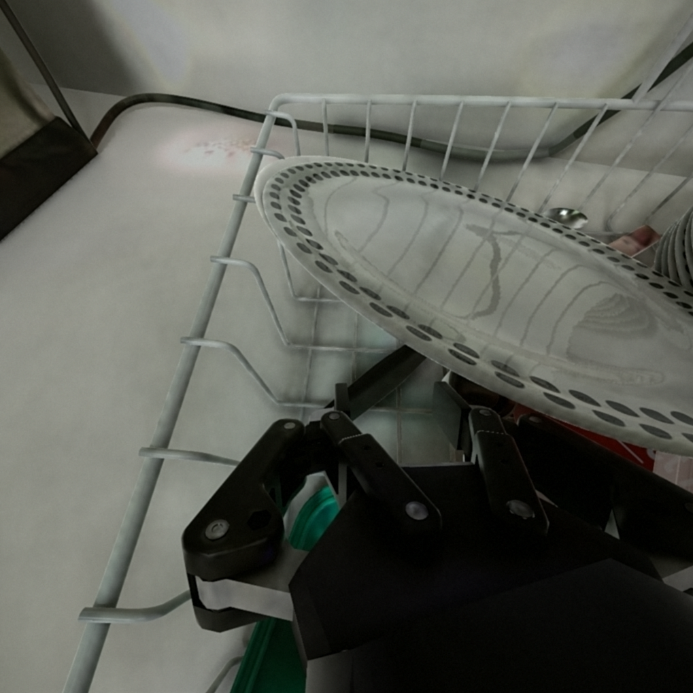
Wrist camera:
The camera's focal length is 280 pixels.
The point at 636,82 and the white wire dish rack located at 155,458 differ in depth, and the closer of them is the white wire dish rack located at 155,458.
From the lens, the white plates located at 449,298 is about 12.1cm away.
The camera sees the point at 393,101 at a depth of 21.0cm.
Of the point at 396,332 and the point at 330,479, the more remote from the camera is the point at 330,479.
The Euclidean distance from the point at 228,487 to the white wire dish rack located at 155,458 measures 3.9cm.
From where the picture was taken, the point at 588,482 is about 10.0cm away.
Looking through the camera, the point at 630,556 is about 6.5cm away.
